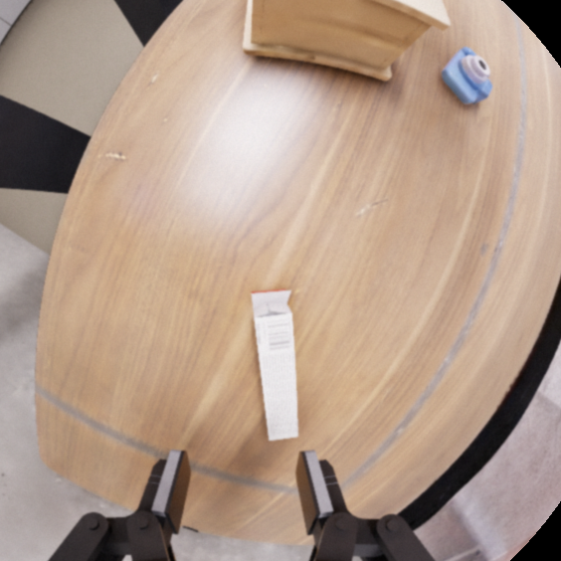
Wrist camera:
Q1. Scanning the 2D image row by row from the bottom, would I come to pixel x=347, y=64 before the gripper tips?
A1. no

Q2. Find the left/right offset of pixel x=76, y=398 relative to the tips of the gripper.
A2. left: 215 millimeters

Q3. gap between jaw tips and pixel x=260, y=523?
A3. 414 millimeters

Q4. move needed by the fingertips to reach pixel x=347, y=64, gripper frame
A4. right: 98 millimeters, then up: 272 millimeters, then forward: 134 millimeters

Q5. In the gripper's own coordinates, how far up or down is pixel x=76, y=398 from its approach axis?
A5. down: 93 millimeters

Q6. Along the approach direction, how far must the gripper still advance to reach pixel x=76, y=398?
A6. 147 millimeters

